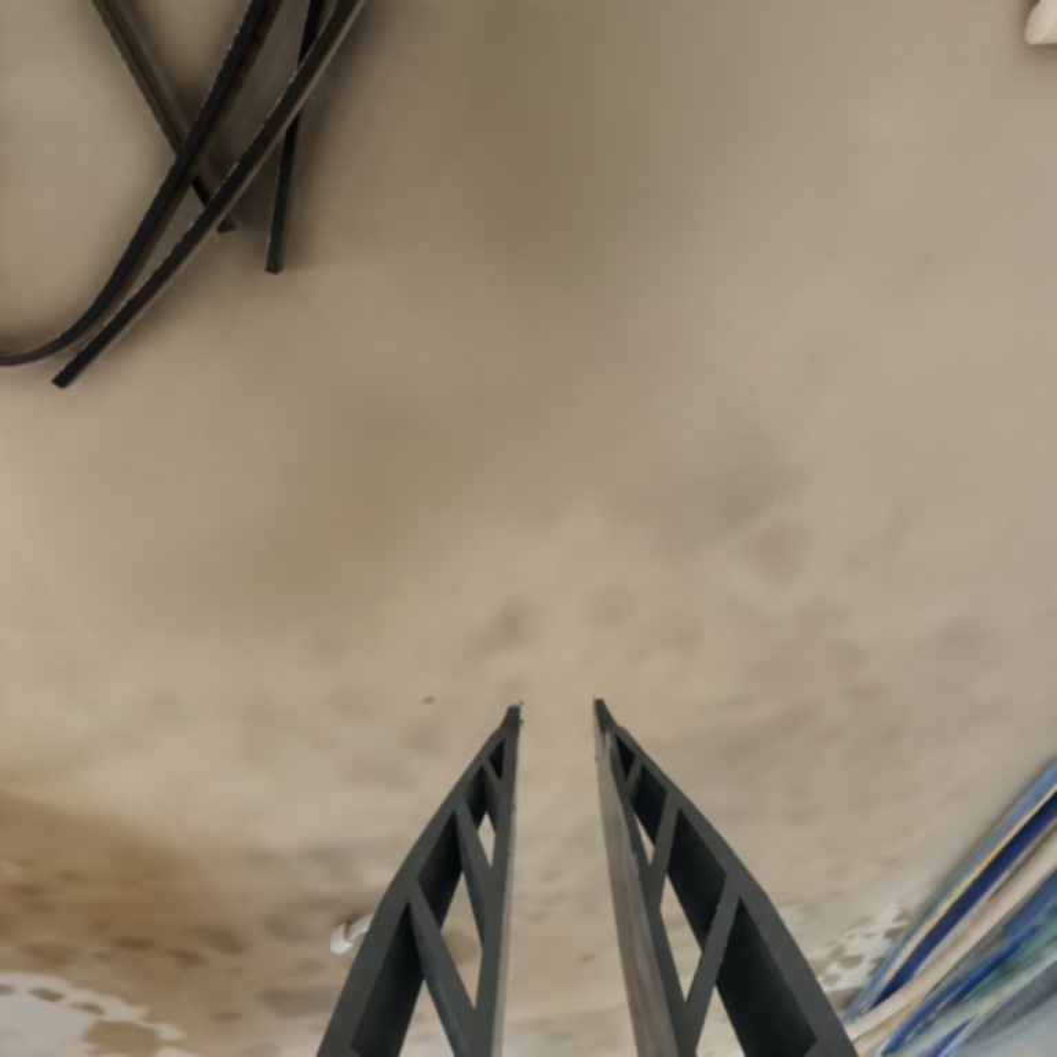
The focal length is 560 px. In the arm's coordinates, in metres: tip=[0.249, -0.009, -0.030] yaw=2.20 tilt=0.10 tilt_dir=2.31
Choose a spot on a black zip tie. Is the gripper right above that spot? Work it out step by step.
Black zip tie: at (293, 101)
Where the gripper would land: (532, 548)
Error right in the image: about -0.036 m
Error up in the image: about 0.088 m
Image right, in the arm's axes = (cos(yaw), sin(yaw)) = (cos(2.20), sin(2.20)) = (-0.589, 0.808)
Image up, in the arm's axes = (-sin(yaw), cos(yaw)) = (-0.808, -0.589)
Move = error right * image right + error up * image up = -0.036 * (-0.589, 0.808) + 0.088 * (-0.808, -0.589) = (-0.050, -0.081) m
Goal = tip + move = (0.249, -0.009) + (-0.050, -0.081) = (0.199, -0.090) m
Distance to move = sqrt((-0.050)^2 + (-0.081)^2) = 0.095 m
Lined up (within 0.02 m)? 0.095 >= 0.02, so no
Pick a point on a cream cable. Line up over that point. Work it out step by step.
Cream cable: at (1034, 865)
Where the gripper would land: (532, 548)
Error right in the image: about 0.212 m
Error up in the image: about -0.166 m
Image right, in the arm's axes = (cos(yaw), sin(yaw)) = (cos(2.20), sin(2.20)) = (-0.589, 0.808)
Image up, in the arm's axes = (-sin(yaw), cos(yaw)) = (-0.808, -0.589)
Move = error right * image right + error up * image up = 0.212 * (-0.589, 0.808) + (-0.166) * (-0.808, -0.589) = (0.009, 0.269) m
Goal = tip + move = (0.249, -0.009) + (0.009, 0.269) = (0.258, 0.260) m
Distance to move = sqrt(0.009^2 + 0.269^2) = 0.269 m
Lined up to begin with (within 0.02 m)? 0.269 >= 0.02, so no
